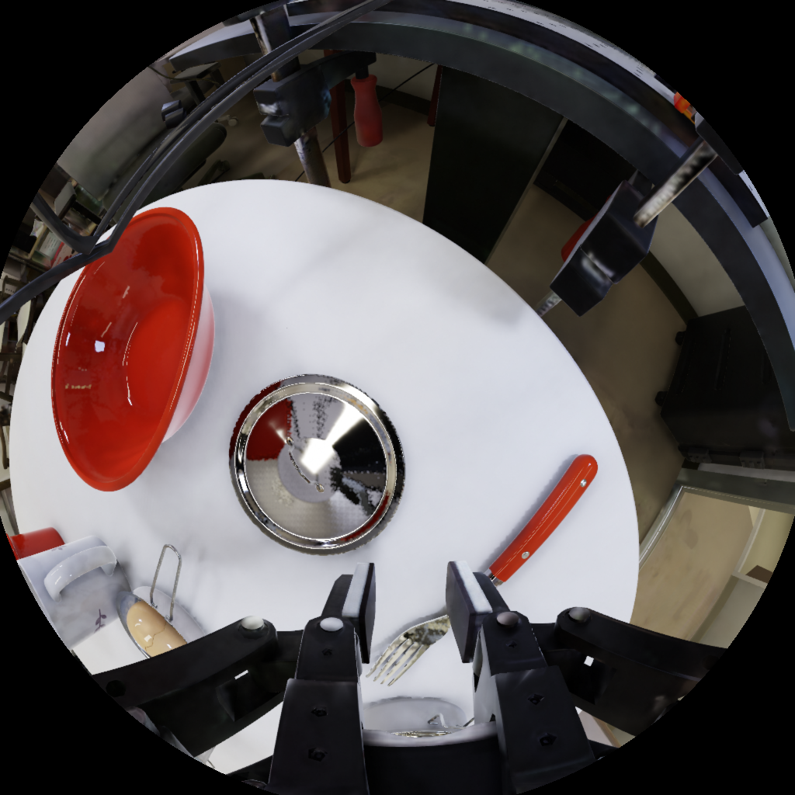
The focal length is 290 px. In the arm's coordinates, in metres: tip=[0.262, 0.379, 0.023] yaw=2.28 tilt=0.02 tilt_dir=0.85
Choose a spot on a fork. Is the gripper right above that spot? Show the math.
Fork: pixel (564, 494)
Going straight down, the gripper lands at: (406, 538)
Gap right in the image ≈ 0.085 m
Gap up in the image ≈ 0.023 m
Image right, in the arm's axes = (cos(yaw), sin(yaw)) = (cos(2.28), sin(2.28)) = (-0.651, 0.759)
Image up, in the arm's axes = (-sin(yaw), cos(yaw)) = (-0.759, -0.651)
Move = gap right · image right + gap up · image up = 0.085 · (-0.651, 0.759) + 0.023 · (-0.759, -0.651) = (-0.073, 0.050) m
New position = tip + move = (0.262, 0.379) + (-0.073, 0.050) = (0.189, 0.429) m
Length of the move = √((-0.073)² + 0.050²) = 0.088 m
Lined up (within 0.02 m)? 0.088 ≥ 0.02, so no
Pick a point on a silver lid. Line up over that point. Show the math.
Silver lid: pixel (308, 475)
Going straight down, the gripper lands at: (406, 538)
Gap right in the image ≈ -0.050 m
Gap up in the image ≈ 0.035 m
Image right, in the arm's axes = (cos(yaw), sin(yaw)) = (cos(2.28), sin(2.28)) = (-0.651, 0.759)
Image up, in the arm's axes = (-sin(yaw), cos(yaw)) = (-0.759, -0.651)
Move = gap right · image right + gap up · image up = -0.050 · (-0.651, 0.759) + 0.035 · (-0.759, -0.651) = (0.006, -0.061) m
New position = tip + move = (0.262, 0.379) + (0.006, -0.061) = (0.268, 0.318) m
Length of the move = √(0.006² + (-0.061)²) = 0.061 m
Lined up already (within 0.02 m)? 0.061 ≥ 0.02, so no
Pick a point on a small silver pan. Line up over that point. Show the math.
Small silver pan: pixel (162, 608)
Going straight down, the gripper lands at: (406, 538)
Gap right in the image ≈ -0.176 m
Gap up in the image ≈ -0.079 m
Image right, in the arm's axes = (cos(yaw), sin(yaw)) = (cos(2.28), sin(2.28)) = (-0.651, 0.759)
Image up, in the arm's axes = (-sin(yaw), cos(yaw)) = (-0.759, -0.651)
Move = gap right · image right + gap up · image up = -0.176 · (-0.651, 0.759) + (-0.079) · (-0.759, -0.651) = (0.175, -0.082) m
New position = tip + move = (0.262, 0.379) + (0.175, -0.082) = (0.437, 0.297) m
Length of the move = √(0.175² + (-0.082)²) = 0.193 m
Lined up already (within 0.02 m)? 0.193 ≥ 0.02, so no
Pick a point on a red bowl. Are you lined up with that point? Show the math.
Red bowl: pixel (161, 321)
Going straight down, the gripper lands at: (406, 538)
Gap right in the image ≈ -0.167 m
Gap up in the image ≈ 0.128 m
Image right, in the arm's axes = (cos(yaw), sin(yaw)) = (cos(2.28), sin(2.28)) = (-0.651, 0.759)
Image up, in the arm's axes = (-sin(yaw), cos(yaw)) = (-0.759, -0.651)
Move = gap right · image right + gap up · image up = -0.167 · (-0.651, 0.759) + 0.128 · (-0.759, -0.651) = (0.012, -0.210) m
New position = tip + move = (0.262, 0.379) + (0.012, -0.210) = (0.274, 0.169) m
Length of the move = √(0.012² + (-0.210)²) = 0.210 m
Lined up (within 0.02 m)? 0.210 ≥ 0.02, so no
